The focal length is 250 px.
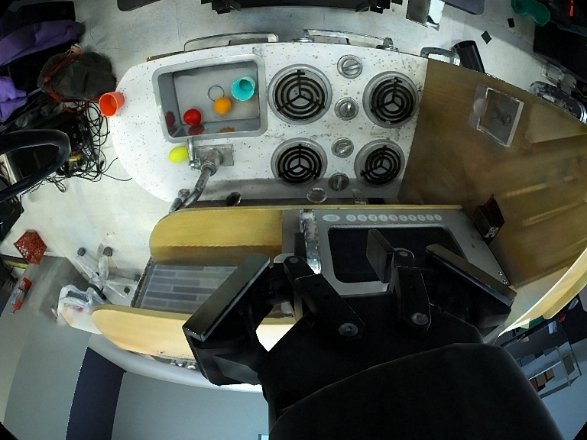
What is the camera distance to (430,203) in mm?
473

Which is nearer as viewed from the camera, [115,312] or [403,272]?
[403,272]

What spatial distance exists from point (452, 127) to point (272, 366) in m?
0.481

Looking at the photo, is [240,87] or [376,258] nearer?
[376,258]

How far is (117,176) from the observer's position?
1179 mm

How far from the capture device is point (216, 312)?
0.079 meters

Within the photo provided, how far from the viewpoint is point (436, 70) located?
380 millimetres

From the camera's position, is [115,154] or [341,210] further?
[115,154]

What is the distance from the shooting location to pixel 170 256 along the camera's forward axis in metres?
0.419

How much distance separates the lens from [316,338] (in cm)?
7.5

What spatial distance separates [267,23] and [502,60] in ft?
3.902

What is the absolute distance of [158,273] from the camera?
1.384ft

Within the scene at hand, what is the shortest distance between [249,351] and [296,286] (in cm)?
3.9

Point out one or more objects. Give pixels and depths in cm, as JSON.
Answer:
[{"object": "orange red cup", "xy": [110, 107], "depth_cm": 42.9}, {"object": "backpack", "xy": [79, 67], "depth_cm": 55.9}, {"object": "faucet", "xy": [174, 206], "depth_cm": 46.2}]

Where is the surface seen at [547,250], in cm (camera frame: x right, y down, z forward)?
(30.3, 3.7, 17.8)

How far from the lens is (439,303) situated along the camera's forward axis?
11.1 centimetres

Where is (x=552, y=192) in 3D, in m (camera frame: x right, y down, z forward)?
(0.302, -0.032, 0.169)

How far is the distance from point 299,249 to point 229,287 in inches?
2.20
